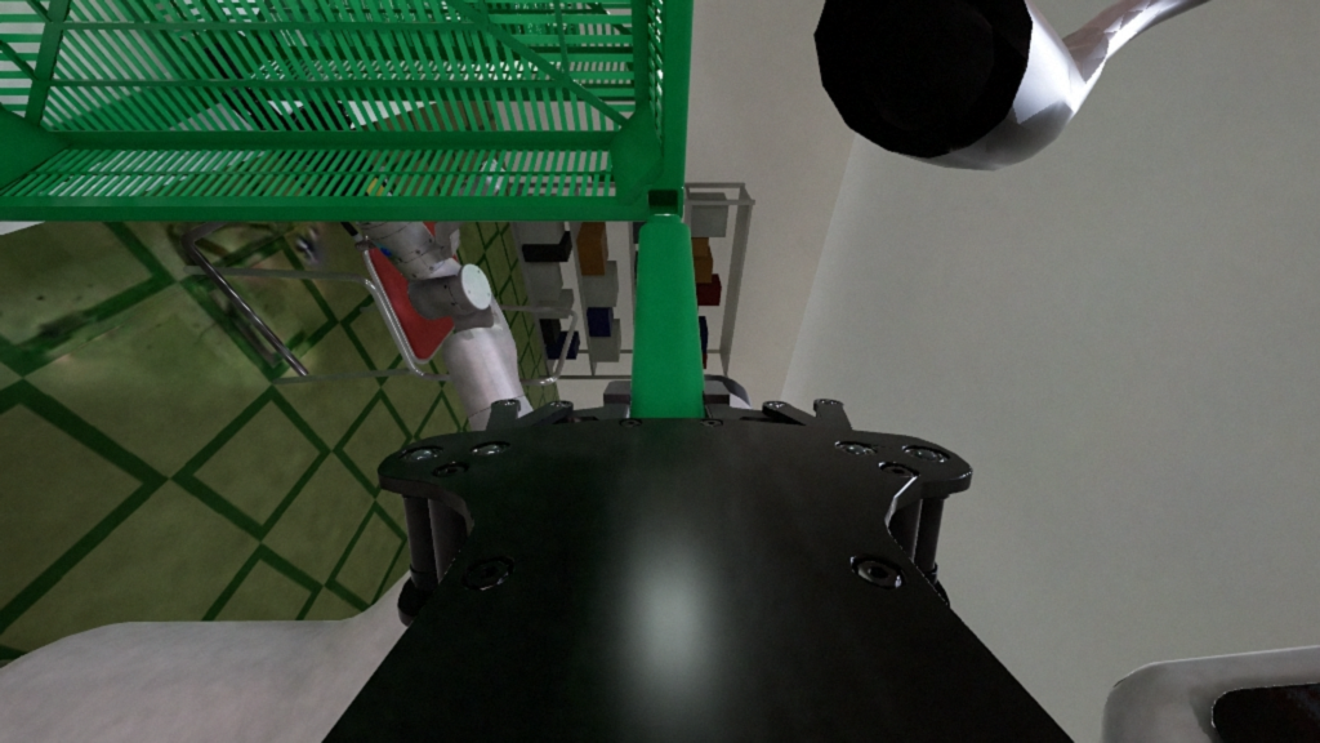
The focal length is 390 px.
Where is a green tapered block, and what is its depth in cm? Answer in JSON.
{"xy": [672, 279], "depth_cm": 14.8}
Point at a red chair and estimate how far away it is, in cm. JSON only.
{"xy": [401, 315], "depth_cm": 105.3}
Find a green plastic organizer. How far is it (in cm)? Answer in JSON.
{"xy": [152, 114], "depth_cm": 21.8}
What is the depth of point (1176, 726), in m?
0.134
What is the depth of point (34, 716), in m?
0.140
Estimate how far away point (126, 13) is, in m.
0.185
